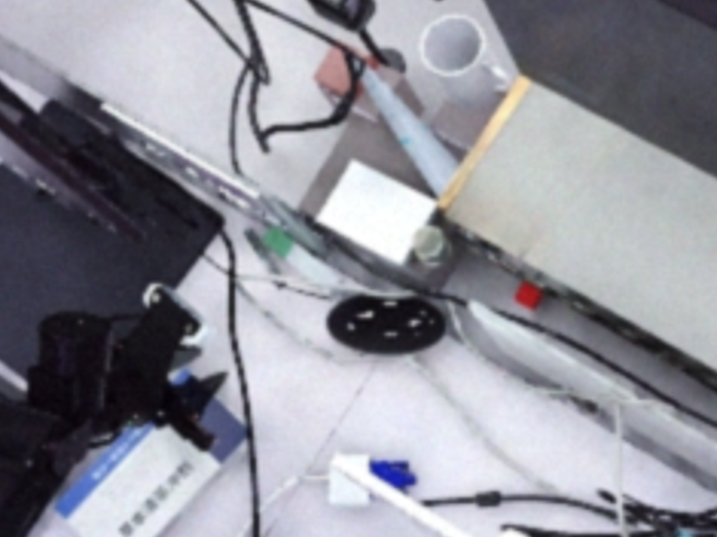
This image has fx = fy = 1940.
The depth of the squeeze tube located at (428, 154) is 5.9 ft.
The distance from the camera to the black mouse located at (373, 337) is 6.0 ft.
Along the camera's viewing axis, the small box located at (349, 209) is 6.0 ft out.
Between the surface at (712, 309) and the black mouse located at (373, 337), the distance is 1.1 ft.
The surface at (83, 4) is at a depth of 6.8 ft.
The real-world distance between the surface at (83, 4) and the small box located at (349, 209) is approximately 1.4 ft.
